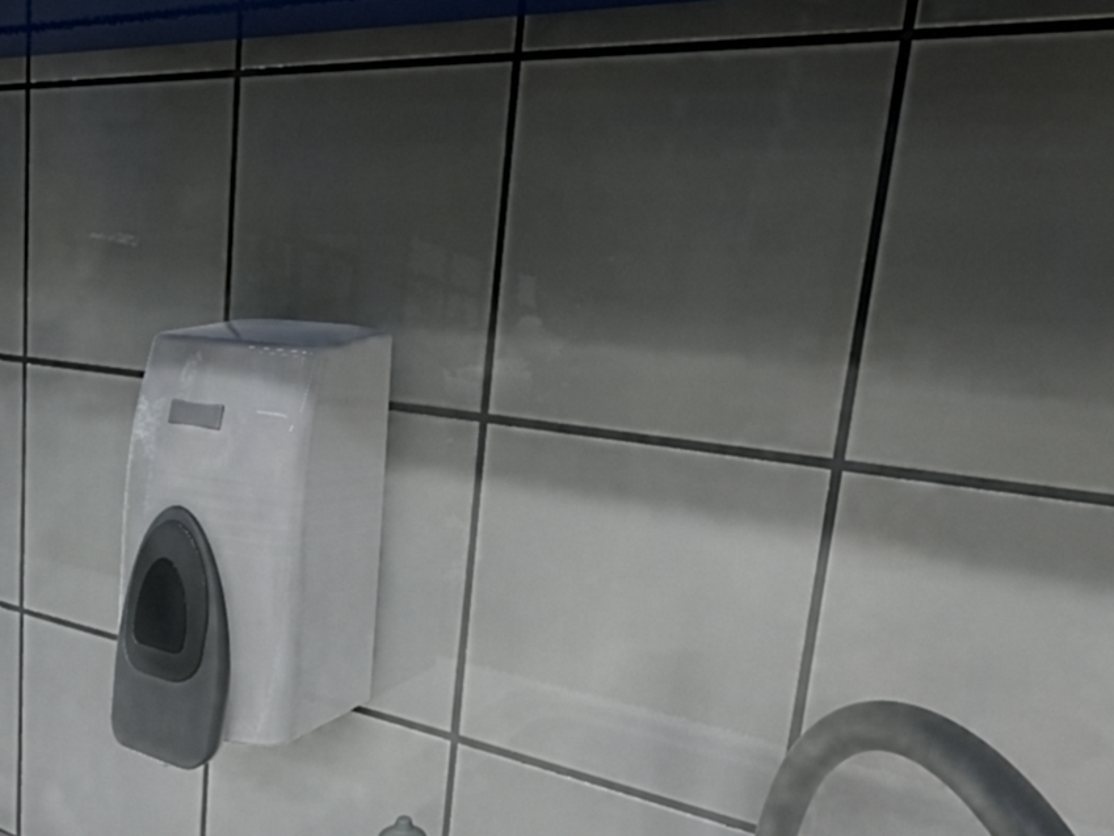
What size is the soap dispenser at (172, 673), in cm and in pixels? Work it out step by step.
Real size ≈ 14.3 cm
Edges: (165, 766), (185, 508)
Apparent size = sqrt((185 - 165)^2 + (766 - 508)^2) = 259 px
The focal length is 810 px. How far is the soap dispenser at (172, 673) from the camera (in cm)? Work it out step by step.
Depth = focal length * real size / apparent size = 810 * 14.3 / 259 = 44.7 cm
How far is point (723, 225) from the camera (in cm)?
41.4
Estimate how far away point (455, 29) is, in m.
0.462
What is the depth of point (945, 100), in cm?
37.1
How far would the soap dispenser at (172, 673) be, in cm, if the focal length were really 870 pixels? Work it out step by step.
Depth = focal length * real size / apparent size = 870 * 14.3 / 259 = 48.0 cm
